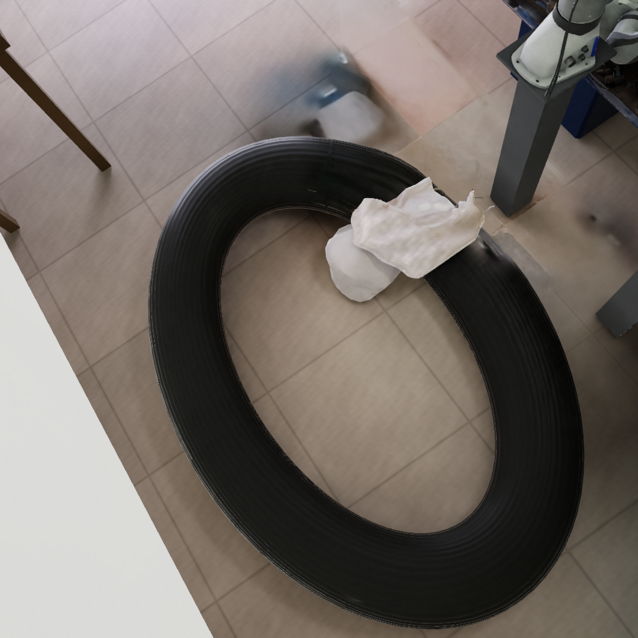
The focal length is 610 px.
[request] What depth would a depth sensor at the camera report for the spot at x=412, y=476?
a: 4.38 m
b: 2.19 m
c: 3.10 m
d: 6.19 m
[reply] b
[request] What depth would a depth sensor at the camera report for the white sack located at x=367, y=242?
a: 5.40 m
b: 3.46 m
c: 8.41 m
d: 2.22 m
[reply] d
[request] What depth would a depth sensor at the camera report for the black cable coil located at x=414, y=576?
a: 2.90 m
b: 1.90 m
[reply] b
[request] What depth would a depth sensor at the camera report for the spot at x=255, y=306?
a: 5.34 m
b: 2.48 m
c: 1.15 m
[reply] b
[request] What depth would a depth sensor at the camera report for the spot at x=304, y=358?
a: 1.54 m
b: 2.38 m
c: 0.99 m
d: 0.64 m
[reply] b
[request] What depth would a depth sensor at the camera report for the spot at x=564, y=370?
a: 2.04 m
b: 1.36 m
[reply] a
